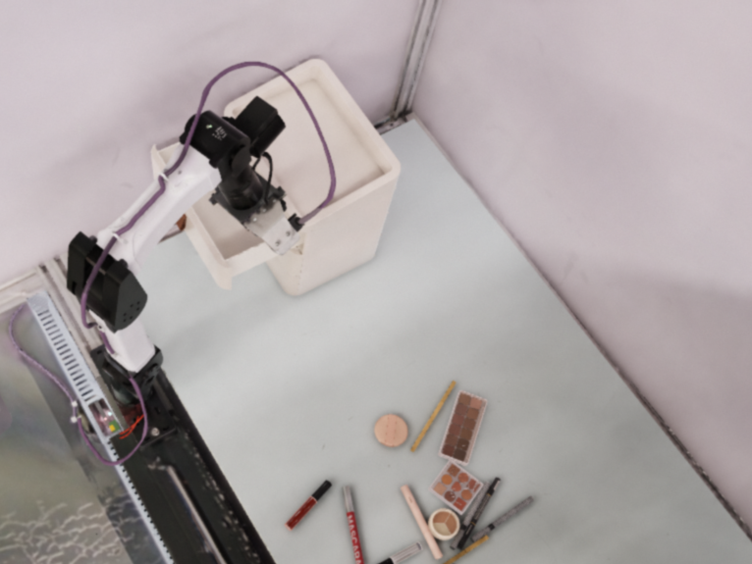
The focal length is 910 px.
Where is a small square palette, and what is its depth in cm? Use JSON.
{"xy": [446, 484], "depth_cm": 153.8}
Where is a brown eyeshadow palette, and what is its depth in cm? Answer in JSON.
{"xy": [470, 417], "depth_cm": 159.0}
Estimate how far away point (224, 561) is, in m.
1.48
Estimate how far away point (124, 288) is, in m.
1.16
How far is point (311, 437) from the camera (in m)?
1.57
